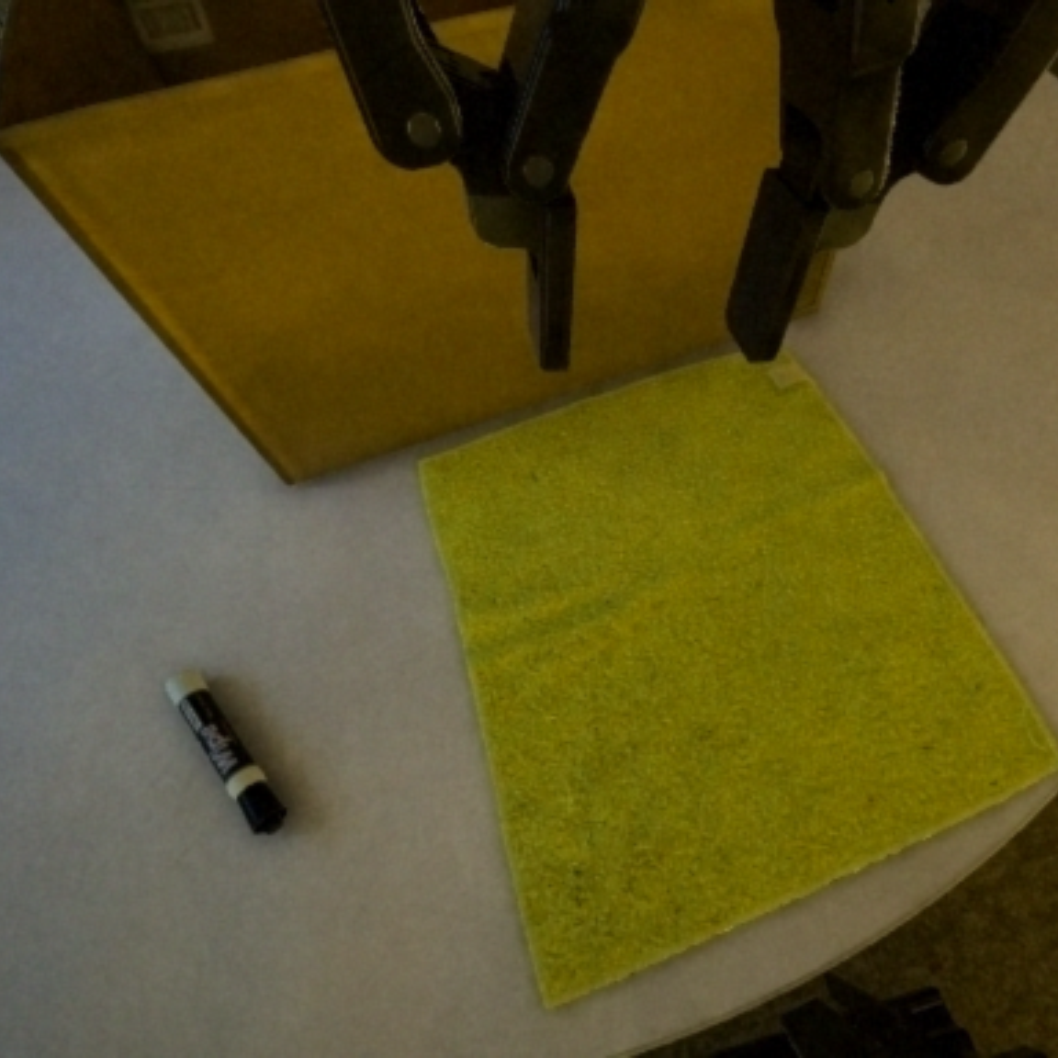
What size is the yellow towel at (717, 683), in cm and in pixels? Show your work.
True size ≈ 36.2 cm
Edges: (590, 397), (810, 892)
Apparent size = sqrt((810 - 590)^2 + (892 - 397)^2) = 542 px
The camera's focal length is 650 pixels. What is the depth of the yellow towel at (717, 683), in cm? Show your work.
Distance from the camera = focal length * true size / apparent size = 650 * 36.2 / 542 = 43.4 cm
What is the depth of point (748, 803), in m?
0.365
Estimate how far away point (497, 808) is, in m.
0.373
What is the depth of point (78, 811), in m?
0.384
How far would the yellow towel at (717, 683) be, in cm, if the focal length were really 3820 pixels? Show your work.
Distance from the camera = focal length * true size / apparent size = 3820 * 36.2 / 542 = 255.1 cm
